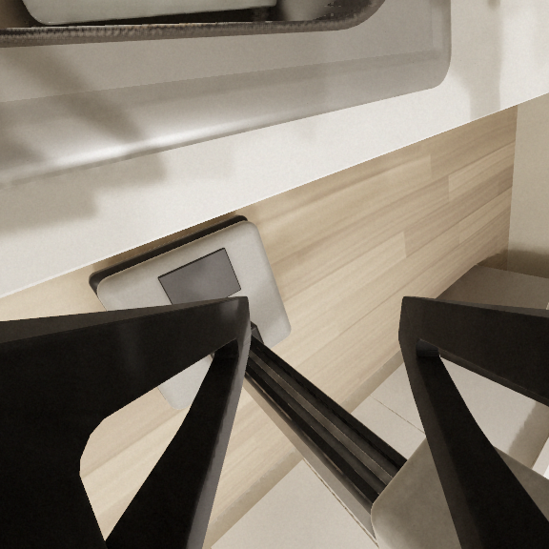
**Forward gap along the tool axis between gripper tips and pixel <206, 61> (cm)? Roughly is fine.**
8

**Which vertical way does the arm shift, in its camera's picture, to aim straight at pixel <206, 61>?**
up

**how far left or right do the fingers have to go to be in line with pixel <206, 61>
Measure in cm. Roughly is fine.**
left: 5

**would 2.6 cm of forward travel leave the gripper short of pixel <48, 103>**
Yes

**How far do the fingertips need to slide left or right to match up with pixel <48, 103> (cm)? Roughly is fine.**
left: 10

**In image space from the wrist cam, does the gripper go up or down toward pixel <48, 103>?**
up

